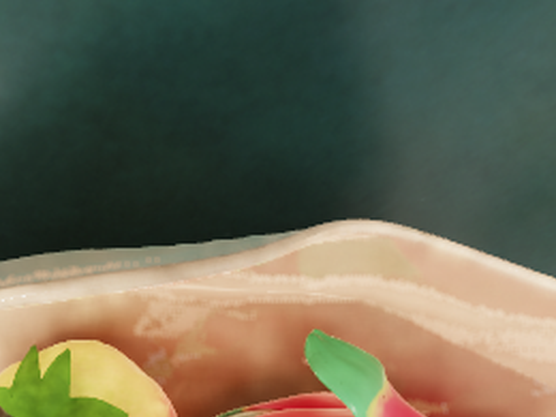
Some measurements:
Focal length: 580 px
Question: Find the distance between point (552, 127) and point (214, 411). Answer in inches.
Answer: 4.7 inches.

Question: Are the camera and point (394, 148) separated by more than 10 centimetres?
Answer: Yes.

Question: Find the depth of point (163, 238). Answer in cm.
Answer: 13.5 centimetres.

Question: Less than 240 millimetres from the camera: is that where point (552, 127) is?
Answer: Yes.

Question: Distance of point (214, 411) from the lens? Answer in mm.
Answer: 189 millimetres.

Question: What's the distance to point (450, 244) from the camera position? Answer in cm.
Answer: 8.4 centimetres.

